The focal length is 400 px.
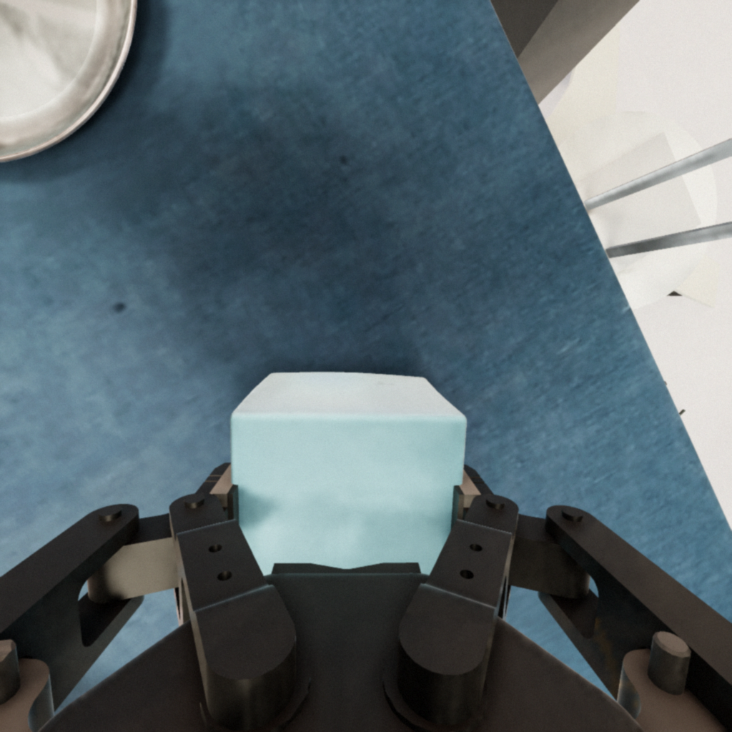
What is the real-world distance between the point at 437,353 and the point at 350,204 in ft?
0.261

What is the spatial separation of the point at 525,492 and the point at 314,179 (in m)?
0.184

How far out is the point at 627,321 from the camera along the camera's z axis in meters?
0.194

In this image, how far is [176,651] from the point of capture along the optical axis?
62 mm

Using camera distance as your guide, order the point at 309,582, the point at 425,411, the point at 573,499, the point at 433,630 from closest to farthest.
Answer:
the point at 433,630
the point at 309,582
the point at 425,411
the point at 573,499

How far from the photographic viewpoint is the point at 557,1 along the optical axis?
0.289 m

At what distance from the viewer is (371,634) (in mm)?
66

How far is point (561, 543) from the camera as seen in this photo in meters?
0.098

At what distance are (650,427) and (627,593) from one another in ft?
0.518

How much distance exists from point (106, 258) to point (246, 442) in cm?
12.3

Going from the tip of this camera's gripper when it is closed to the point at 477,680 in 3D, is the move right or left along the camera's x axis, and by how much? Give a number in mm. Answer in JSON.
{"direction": "right", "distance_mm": 22}

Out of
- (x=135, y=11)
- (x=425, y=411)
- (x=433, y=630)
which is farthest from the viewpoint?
(x=135, y=11)

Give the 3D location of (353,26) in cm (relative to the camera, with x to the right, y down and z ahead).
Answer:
(-0.5, -14.3, 16.8)

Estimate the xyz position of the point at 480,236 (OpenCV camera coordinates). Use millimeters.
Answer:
(53, -60, 184)

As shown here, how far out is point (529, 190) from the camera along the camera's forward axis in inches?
7.16

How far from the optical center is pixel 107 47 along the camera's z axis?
0.534 ft

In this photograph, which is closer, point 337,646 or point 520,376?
point 337,646

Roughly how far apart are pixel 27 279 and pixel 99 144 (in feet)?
0.222

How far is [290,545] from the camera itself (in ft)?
0.397

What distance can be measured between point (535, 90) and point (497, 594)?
596 millimetres

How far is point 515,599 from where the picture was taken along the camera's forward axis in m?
0.215

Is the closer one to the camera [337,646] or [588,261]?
[337,646]

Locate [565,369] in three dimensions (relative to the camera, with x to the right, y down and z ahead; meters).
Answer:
(0.098, 0.002, 0.196)

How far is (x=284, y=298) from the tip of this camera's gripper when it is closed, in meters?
0.085

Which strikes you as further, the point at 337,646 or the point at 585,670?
the point at 585,670

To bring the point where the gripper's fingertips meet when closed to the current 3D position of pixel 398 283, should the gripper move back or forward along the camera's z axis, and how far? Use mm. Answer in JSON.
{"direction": "forward", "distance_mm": 34}

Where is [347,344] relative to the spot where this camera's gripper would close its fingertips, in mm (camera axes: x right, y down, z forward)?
(-1, -52, 37)
